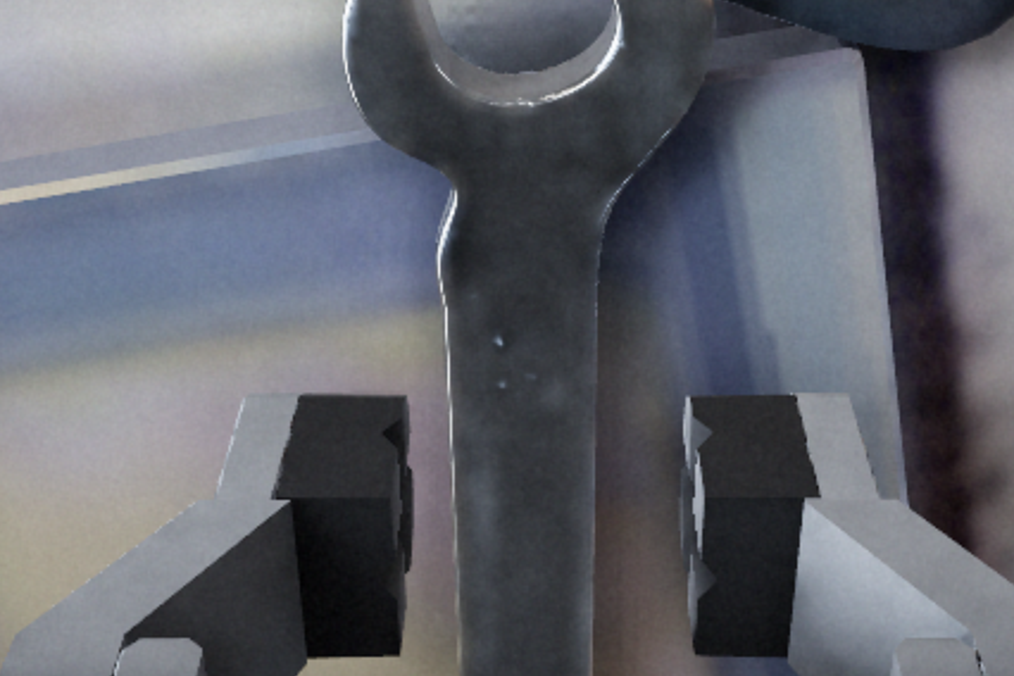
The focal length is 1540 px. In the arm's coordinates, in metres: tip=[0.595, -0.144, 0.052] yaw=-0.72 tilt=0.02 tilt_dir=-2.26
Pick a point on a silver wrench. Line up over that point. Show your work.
Silver wrench: pixel (531, 293)
Spot straight below the gripper: (546, 348)
Error right in the picture ≈ -0.002 m
Error up in the picture ≈ 0.006 m
Picture right, in the arm's axes = (cos(yaw), sin(yaw)) = (cos(-0.72), sin(-0.72)) = (0.752, -0.659)
Picture up, in the arm's axes = (-sin(yaw), cos(yaw)) = (0.659, 0.752)
Move = error right × picture right + error up × picture up = -0.002 × (0.752, -0.659) + 0.006 × (0.659, 0.752) = (0.002, 0.006) m
New position = tip + move = (0.595, -0.144) + (0.002, 0.006) = (0.597, -0.138) m
Distance to move = √(0.002² + 0.006²) = 0.006 m
Lined up already (within 0.02 m)? 0.006 < 0.02, so yes
